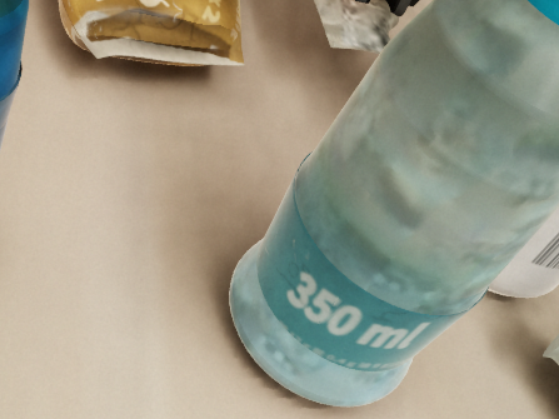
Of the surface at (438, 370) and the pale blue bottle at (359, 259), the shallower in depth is the pale blue bottle at (359, 259).
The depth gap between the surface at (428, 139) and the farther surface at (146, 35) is 128 mm.
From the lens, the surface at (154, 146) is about 317 mm away.
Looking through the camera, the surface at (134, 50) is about 319 mm away.
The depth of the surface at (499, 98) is 188 mm.
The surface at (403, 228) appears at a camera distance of 211 mm.
